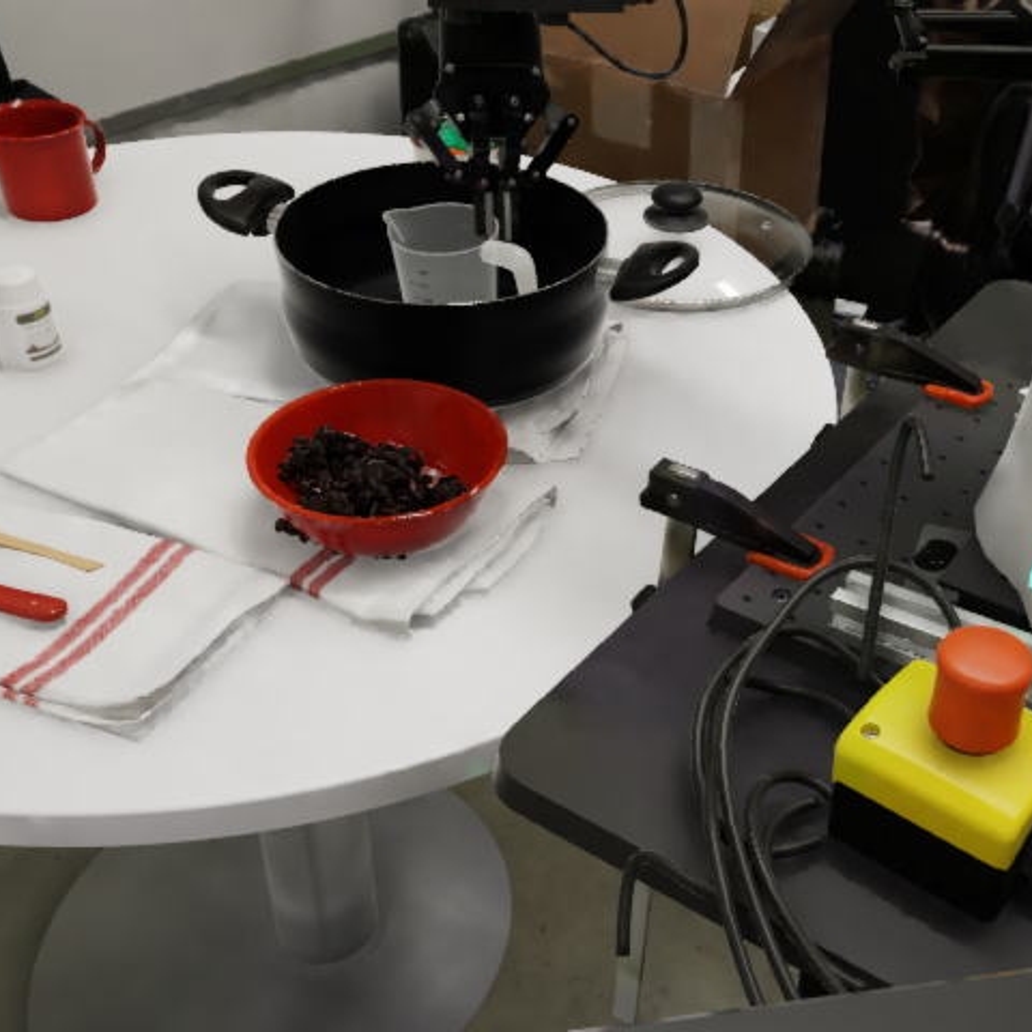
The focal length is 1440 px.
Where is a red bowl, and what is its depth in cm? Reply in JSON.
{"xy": [454, 431], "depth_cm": 96.2}
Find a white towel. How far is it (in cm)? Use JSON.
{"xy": [125, 689], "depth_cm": 78.3}
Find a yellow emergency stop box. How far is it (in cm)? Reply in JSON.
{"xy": [1002, 841], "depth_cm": 53.9}
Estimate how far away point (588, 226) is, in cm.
111.8
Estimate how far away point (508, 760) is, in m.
0.631
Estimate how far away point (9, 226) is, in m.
1.249
